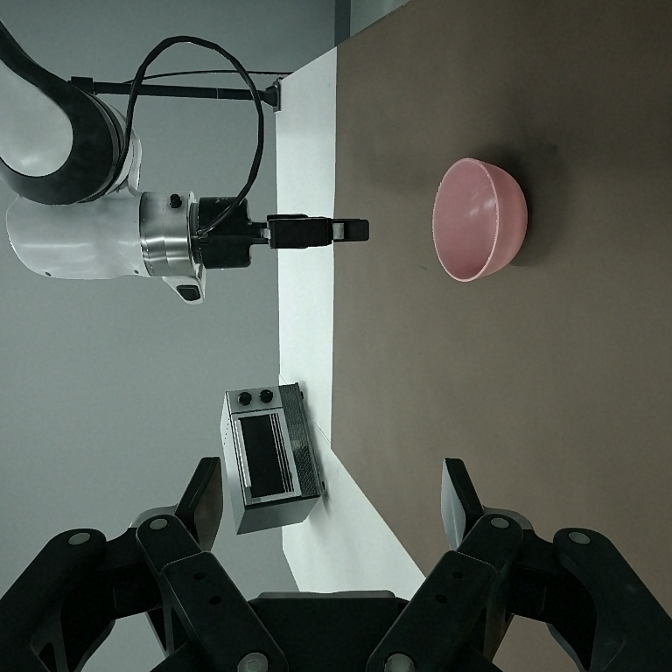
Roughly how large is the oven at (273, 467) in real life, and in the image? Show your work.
True span ~ 34.8 cm
Edges: (261, 387), (282, 525)
Span in pixels = sqrt((282 - 261)**2 + (525 - 387)**2) = 140 px
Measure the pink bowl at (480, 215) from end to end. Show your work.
True span ~ 10.7 cm
Edges: (480, 161), (480, 277)
Span in pixels = 277 - 161 = 116 px
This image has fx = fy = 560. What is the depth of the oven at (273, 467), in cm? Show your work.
Distance from the camera = focal length * true span / span in pixels = 560 * 34.8 / 140 = 139.2 cm
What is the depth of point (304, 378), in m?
1.385
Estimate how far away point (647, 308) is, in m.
0.427
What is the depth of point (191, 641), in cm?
11.2
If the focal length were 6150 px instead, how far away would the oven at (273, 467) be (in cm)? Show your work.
Distance from the camera = focal length * true span / span in pixels = 6150 * 34.8 / 140 = 1528.7 cm
